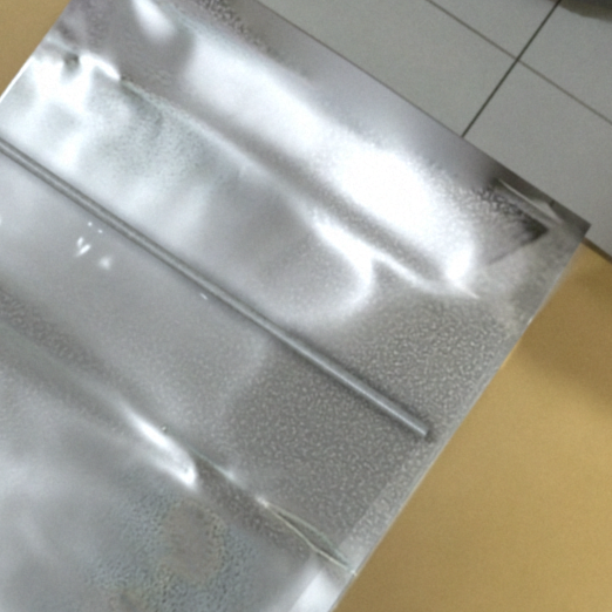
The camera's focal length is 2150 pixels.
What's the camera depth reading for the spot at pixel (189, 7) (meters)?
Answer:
Approx. 1.69 metres
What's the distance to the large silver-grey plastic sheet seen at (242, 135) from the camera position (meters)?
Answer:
Approx. 1.67 metres
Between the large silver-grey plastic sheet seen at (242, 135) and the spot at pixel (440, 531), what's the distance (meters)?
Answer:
Approx. 0.34 metres
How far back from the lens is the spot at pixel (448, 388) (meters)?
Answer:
Approx. 1.64 metres
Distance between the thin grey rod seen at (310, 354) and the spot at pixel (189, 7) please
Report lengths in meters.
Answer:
Approx. 0.29 metres
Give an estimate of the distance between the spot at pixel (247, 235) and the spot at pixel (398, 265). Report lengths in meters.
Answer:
Approx. 0.12 metres
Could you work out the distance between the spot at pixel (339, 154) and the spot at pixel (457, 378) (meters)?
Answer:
Approx. 0.20 metres
